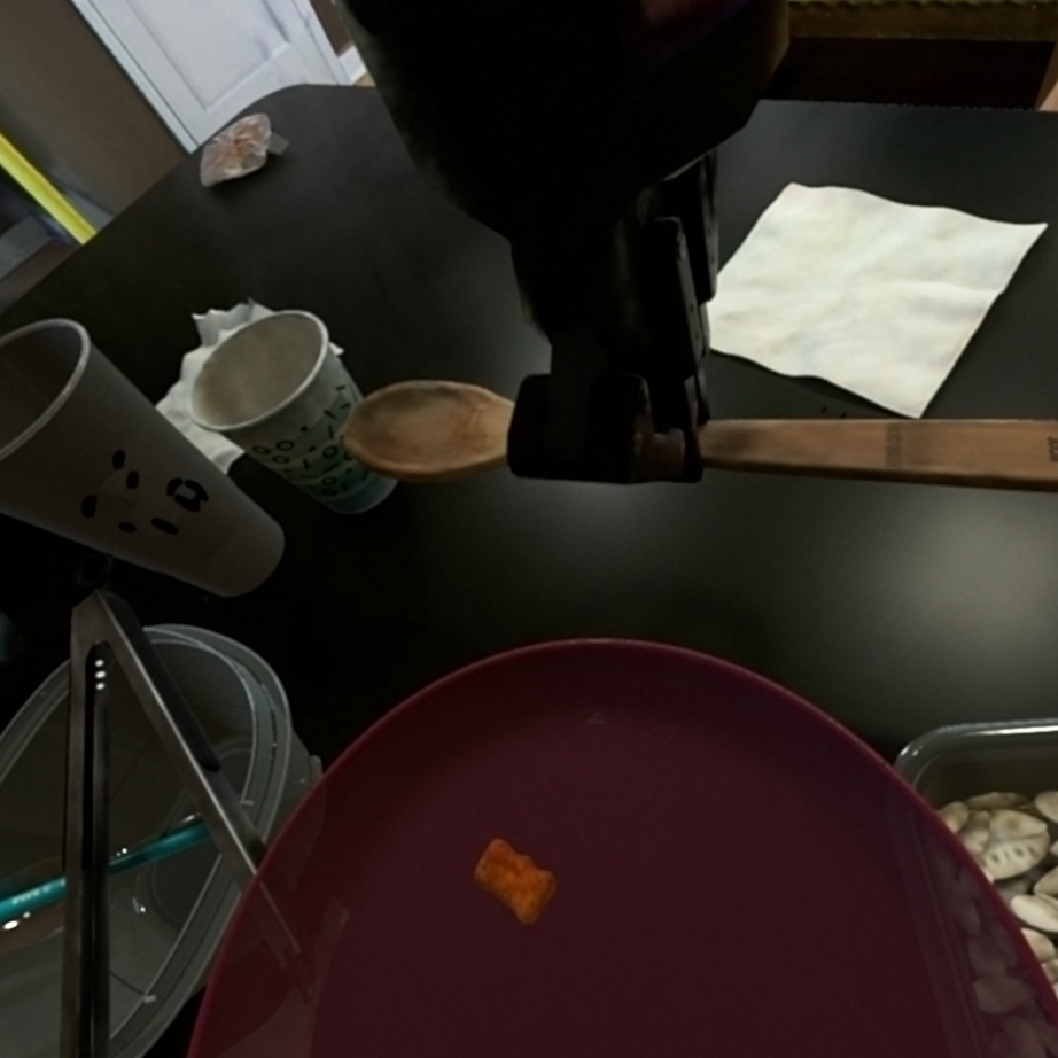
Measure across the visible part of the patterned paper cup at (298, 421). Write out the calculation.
True span ≈ 7.6 cm
Opposite edges: (270, 468), (338, 359)
Span in the image = √((338 - 270)² + (468 - 359)²) = 128 px
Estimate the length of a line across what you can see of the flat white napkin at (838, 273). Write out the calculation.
True span ≈ 16.3 cm
Opposite edges: (744, 242), (981, 321)
Span in the image = √((981 - 744)² + (321 - 242)²) = 250 px
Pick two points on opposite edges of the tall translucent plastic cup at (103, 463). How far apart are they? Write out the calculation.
True span ≈ 8.5 cm
Opposite edges: (76, 541), (132, 384)
Span in the image = √((132 - 76)² + (541 - 384)²) = 167 px
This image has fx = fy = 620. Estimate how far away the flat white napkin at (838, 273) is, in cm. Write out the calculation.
Depth = focal length × true span / span in the image = 620 × 16.3 / 250 = 40.4 cm
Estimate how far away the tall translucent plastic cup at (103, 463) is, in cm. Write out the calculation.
Depth = focal length × true span / span in the image = 620 × 8.5 / 167 = 31.6 cm
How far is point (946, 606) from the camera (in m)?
0.29
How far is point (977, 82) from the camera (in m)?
0.49
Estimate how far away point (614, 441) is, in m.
0.12
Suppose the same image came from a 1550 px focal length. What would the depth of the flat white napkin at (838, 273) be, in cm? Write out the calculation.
Depth = focal length × true span / span in the image = 1550 × 16.3 / 250 = 101.1 cm
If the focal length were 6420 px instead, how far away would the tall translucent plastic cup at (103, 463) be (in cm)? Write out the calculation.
Depth = focal length × true span / span in the image = 6420 × 8.5 / 167 = 326.8 cm
